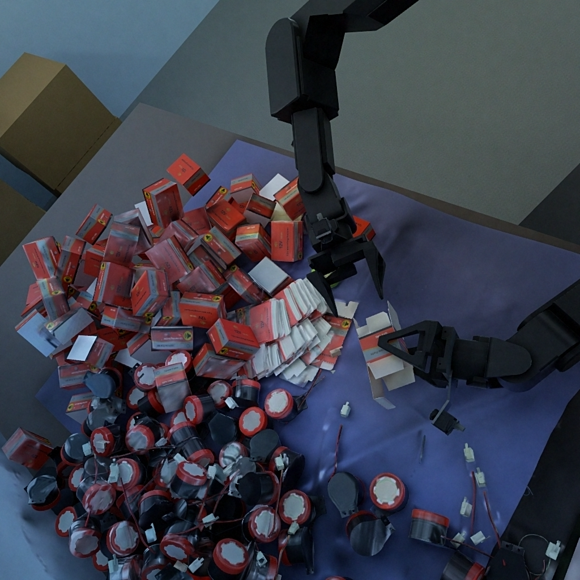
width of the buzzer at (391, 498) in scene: 2.4 in
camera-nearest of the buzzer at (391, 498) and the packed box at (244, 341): the buzzer
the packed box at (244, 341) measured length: 4.1 in
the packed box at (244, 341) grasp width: 2.7 in
